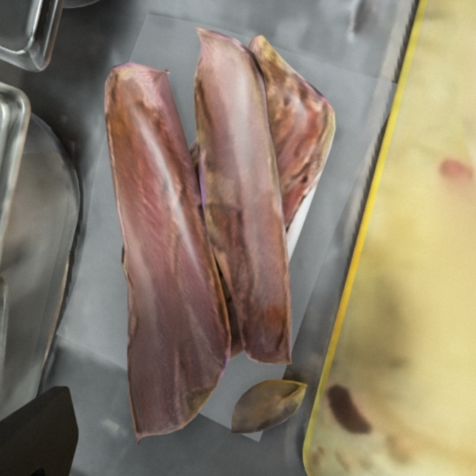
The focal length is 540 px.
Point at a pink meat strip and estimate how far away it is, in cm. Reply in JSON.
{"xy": [177, 337], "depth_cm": 24.6}
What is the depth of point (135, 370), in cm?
25.1
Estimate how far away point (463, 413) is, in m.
0.243
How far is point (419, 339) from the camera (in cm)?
24.4
